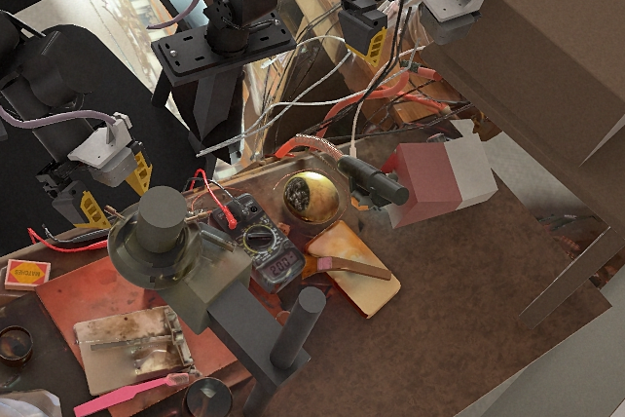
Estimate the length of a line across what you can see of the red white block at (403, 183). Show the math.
True size ~ 18.9 cm
Opposite edges: (351, 199), (487, 158)
Size in the image = sqrt((487 - 351)**2 + (199 - 158)**2) = 142 px
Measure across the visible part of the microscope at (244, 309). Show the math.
True size ~ 24.5 cm
Opposite edges: (143, 194), (299, 372)
Size in the image = sqrt((299 - 143)**2 + (372 - 194)**2) = 237 px
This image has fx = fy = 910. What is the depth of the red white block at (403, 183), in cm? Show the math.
Depth = focal length * true size / size in the image = 910 * 18.9 / 142 = 121.1 cm
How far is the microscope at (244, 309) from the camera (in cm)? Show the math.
Depth = focal length * true size / size in the image = 910 * 24.5 / 237 = 94.1 cm
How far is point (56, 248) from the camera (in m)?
1.164
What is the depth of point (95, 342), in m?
1.085
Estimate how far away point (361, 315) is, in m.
1.194
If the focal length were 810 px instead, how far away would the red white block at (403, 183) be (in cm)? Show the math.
Depth = focal length * true size / size in the image = 810 * 18.9 / 142 = 107.8 cm
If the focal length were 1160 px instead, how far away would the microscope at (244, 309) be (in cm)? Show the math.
Depth = focal length * true size / size in the image = 1160 * 24.5 / 237 = 119.9 cm
